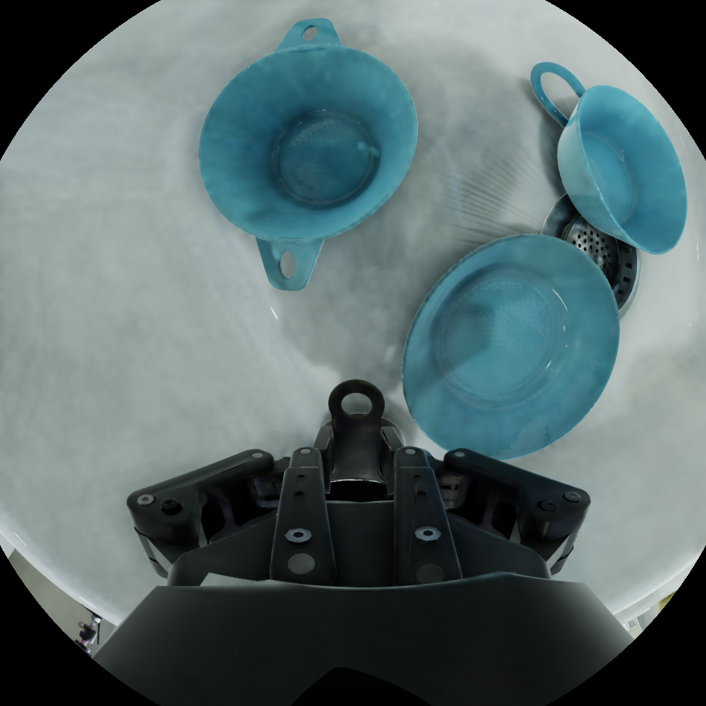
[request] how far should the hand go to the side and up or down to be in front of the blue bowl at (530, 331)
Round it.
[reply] right by 5 inches, up by 2 inches
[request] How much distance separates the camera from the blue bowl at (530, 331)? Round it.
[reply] around 6 inches
